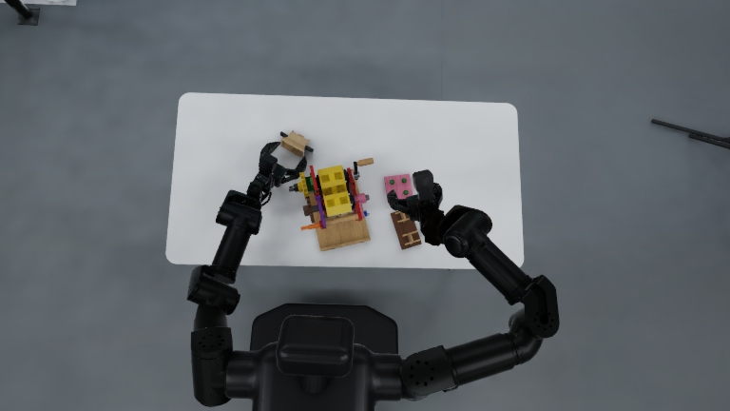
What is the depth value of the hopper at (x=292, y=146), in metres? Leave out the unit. 1.70
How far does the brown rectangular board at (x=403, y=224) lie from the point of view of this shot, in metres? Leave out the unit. 1.71
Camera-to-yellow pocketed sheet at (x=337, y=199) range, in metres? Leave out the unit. 1.52
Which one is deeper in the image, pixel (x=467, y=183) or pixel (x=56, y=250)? pixel (x=56, y=250)
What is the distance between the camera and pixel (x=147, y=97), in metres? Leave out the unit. 2.59
